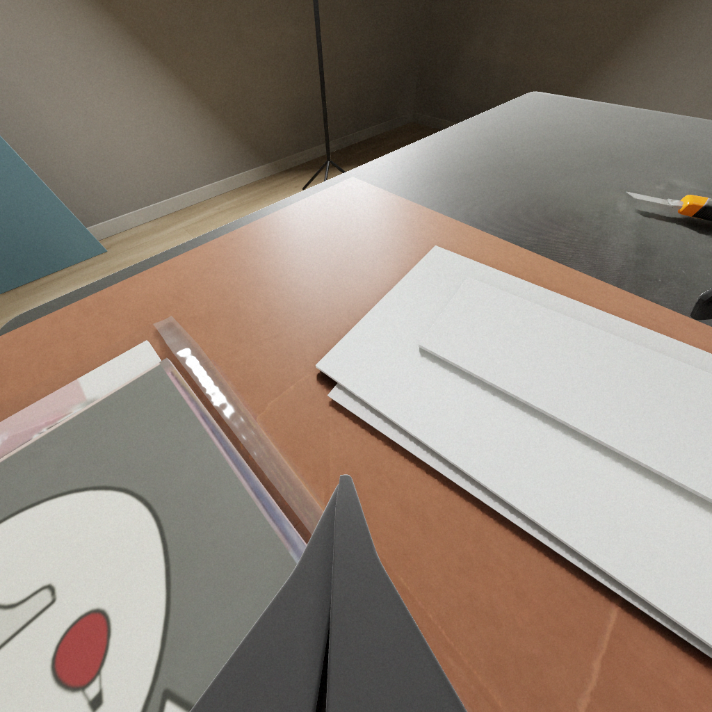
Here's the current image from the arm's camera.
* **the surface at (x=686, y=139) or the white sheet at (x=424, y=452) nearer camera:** the white sheet at (x=424, y=452)
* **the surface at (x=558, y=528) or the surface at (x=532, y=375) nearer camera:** the surface at (x=558, y=528)
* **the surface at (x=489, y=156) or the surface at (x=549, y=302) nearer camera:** the surface at (x=549, y=302)
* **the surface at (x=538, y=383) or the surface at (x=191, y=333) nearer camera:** the surface at (x=538, y=383)
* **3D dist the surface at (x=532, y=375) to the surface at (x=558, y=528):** 95 millimeters
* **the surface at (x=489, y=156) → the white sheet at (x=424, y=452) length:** 549 millimeters
